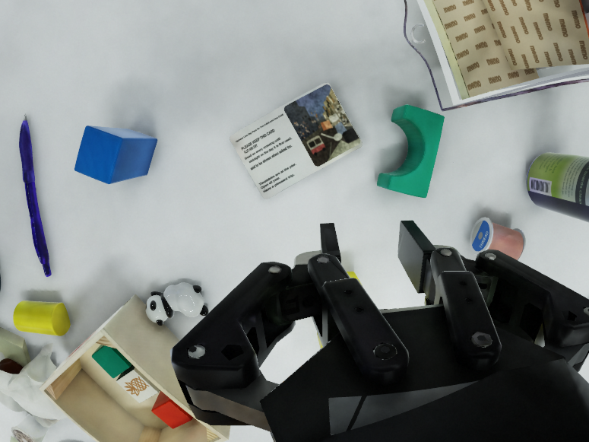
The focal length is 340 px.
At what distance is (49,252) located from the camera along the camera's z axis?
0.257 m

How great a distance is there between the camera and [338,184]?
9.69 inches

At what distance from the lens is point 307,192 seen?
0.247m

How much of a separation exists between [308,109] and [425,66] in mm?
98

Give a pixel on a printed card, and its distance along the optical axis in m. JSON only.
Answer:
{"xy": [273, 154], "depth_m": 0.239}

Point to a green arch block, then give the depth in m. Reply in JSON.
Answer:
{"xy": [419, 160], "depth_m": 0.216}

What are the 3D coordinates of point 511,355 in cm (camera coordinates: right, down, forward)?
(5.6, 3.6, 7.0)

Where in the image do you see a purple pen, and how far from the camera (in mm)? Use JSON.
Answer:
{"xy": [26, 157], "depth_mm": 227}

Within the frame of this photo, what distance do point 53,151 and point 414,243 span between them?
28.9 cm

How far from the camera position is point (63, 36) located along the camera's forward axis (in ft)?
0.699

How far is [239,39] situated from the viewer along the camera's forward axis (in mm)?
220

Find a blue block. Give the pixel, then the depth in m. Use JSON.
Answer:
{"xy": [98, 163], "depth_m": 0.180}

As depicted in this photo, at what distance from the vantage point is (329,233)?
0.507ft

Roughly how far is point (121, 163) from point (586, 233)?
0.426m

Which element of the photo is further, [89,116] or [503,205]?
[503,205]

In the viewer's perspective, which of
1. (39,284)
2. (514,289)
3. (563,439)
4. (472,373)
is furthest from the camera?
(39,284)

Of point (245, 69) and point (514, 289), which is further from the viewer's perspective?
point (245, 69)

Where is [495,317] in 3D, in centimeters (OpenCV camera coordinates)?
(8.0, 4.0, 11.4)

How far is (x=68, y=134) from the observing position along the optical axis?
0.233m

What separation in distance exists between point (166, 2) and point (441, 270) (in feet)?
0.864

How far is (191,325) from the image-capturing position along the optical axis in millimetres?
272
